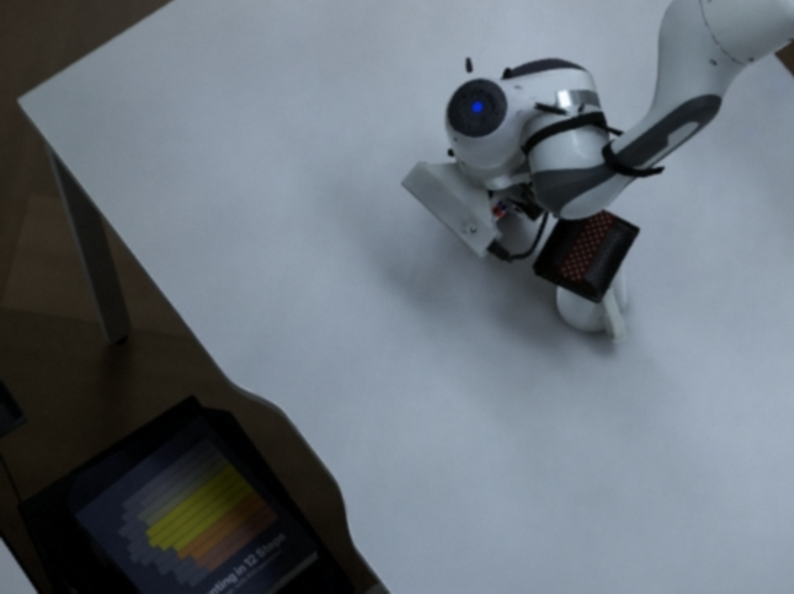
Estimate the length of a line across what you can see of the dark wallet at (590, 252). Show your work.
Physical span: about 9.3 cm
Edges: (551, 231), (619, 268)
Apparent span = sqrt((619 - 551)^2 + (268 - 231)^2) = 77 px
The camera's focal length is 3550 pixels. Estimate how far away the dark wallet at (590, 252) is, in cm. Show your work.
Depth = focal length * physical span / apparent span = 3550 * 9.3 / 77 = 428.8 cm
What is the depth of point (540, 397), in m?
4.253
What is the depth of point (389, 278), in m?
4.319
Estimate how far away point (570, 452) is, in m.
4.224
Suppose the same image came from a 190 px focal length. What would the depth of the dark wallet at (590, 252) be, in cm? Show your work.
Depth = focal length * physical span / apparent span = 190 * 9.3 / 77 = 22.9 cm
